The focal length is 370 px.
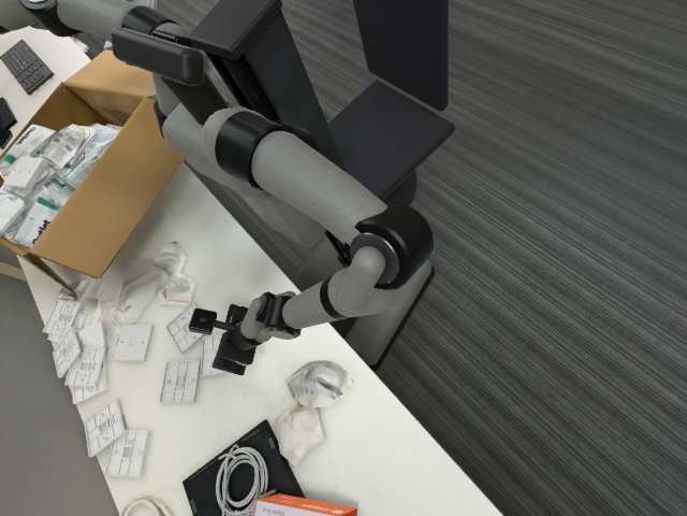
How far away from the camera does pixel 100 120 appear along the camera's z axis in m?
1.23

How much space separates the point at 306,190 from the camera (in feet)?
1.39

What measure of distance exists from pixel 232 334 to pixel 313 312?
10.48 inches

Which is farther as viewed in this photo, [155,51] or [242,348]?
[242,348]

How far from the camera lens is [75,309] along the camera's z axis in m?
0.98

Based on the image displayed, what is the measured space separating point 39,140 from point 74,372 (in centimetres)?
64.2

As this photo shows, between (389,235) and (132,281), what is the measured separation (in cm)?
84.8

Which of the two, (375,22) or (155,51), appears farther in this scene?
(375,22)

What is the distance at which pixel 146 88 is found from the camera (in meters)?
1.04

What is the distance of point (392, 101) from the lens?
1.47 meters

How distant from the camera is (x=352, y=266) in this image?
1.317 ft

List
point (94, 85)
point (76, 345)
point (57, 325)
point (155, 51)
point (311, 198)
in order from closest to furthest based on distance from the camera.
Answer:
point (311, 198), point (155, 51), point (76, 345), point (57, 325), point (94, 85)

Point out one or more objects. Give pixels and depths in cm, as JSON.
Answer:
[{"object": "bagged faceplate", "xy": [72, 140], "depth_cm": 99.0}, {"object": "black laptop", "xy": [275, 461], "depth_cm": 69.7}]

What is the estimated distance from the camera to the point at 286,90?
0.67m

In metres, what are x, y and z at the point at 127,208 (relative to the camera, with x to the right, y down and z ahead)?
(-0.537, -0.124, 0.910)

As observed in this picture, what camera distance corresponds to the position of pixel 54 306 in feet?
3.27

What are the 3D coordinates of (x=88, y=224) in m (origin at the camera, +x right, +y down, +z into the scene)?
(-0.614, -0.081, 0.883)

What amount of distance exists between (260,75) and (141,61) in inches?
6.97
